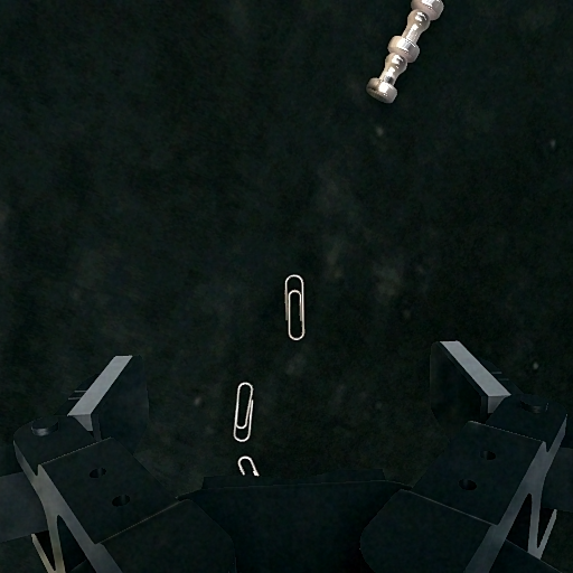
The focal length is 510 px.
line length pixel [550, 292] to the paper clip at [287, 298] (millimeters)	115
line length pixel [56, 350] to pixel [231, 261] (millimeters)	86
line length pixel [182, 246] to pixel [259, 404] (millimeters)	78
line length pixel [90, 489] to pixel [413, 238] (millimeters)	168
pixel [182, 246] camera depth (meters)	0.21
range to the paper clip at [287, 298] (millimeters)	214
